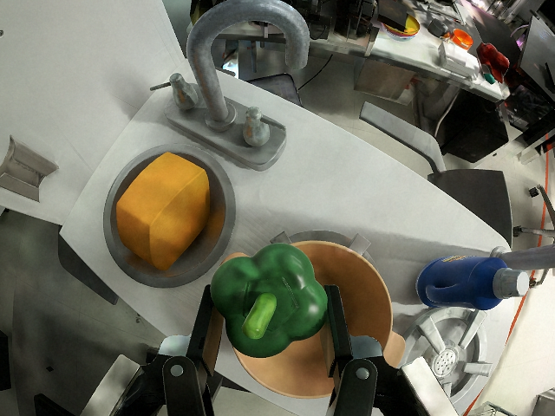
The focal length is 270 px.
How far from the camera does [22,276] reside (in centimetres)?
105.7

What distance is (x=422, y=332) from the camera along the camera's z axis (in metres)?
0.221

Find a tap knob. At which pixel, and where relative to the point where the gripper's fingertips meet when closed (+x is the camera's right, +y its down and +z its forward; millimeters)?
(254, 130), offset (-19, -115, 124)

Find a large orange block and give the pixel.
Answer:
[146,207]

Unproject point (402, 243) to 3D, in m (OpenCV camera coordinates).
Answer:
(0.135, 0.038, 0.265)

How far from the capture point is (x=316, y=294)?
0.102m

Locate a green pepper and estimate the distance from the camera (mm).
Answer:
[278,292], 100 mm

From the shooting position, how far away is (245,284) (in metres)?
0.100

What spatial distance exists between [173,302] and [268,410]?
1.095 m

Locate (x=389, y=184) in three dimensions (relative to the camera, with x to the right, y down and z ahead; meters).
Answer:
(0.125, -0.027, 0.281)

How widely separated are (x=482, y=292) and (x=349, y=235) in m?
0.144

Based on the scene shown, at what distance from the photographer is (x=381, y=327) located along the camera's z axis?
0.182 m

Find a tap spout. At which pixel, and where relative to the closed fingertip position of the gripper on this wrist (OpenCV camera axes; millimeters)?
(300, 37), offset (21, -173, 55)

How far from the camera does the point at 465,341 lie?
0.703 ft

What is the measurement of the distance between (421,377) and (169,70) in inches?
15.82

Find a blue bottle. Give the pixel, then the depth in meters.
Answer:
(466, 287), 0.167 meters

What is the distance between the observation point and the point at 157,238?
0.237 m

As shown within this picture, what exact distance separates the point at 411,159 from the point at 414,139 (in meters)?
0.807

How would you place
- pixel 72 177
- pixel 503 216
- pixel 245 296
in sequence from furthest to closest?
pixel 503 216
pixel 72 177
pixel 245 296

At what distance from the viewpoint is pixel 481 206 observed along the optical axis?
0.436 meters

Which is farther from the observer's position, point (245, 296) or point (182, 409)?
point (245, 296)

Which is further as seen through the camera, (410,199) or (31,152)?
(410,199)
